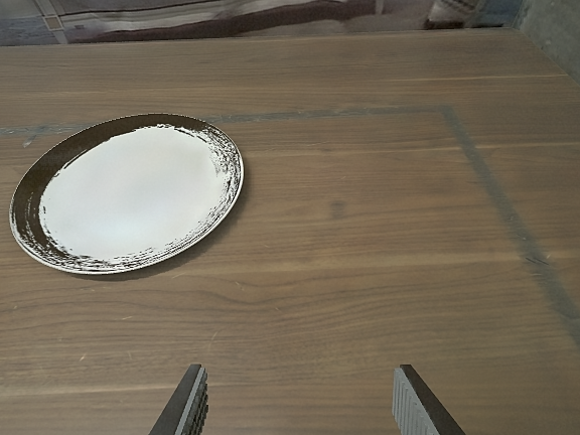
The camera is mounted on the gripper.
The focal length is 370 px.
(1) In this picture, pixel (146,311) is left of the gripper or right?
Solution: From what I can see, left.
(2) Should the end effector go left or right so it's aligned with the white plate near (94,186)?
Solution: My answer: left.
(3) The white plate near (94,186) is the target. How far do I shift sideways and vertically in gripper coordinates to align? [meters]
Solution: It's 0.234 m left and 0.068 m up.
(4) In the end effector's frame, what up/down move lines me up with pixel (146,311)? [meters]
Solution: Go 0.039 m down.
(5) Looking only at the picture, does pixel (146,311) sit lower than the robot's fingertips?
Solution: No.
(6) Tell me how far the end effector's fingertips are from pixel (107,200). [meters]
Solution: About 0.344 m from pixel (107,200).
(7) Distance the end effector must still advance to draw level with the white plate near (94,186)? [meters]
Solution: 0.284 m along the approach axis.
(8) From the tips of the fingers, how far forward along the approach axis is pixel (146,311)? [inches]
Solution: 6.4 in or so.
